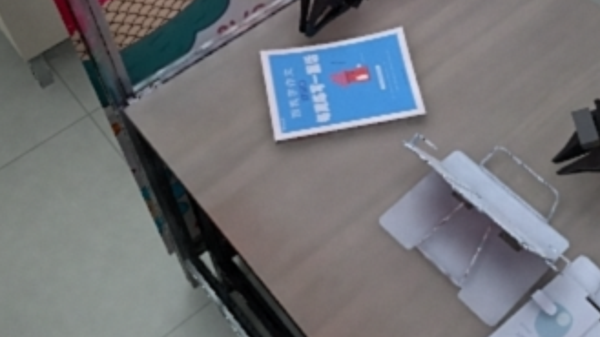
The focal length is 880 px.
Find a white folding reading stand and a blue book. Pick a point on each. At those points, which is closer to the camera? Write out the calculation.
White folding reading stand: at (553, 321), depth ~ 110.7 cm
Blue book: at (301, 101), depth ~ 130.3 cm
Depths: 110.7 < 130.3
Closer: white folding reading stand
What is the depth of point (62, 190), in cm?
206.3
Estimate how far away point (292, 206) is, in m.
1.218
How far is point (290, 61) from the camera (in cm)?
134.2
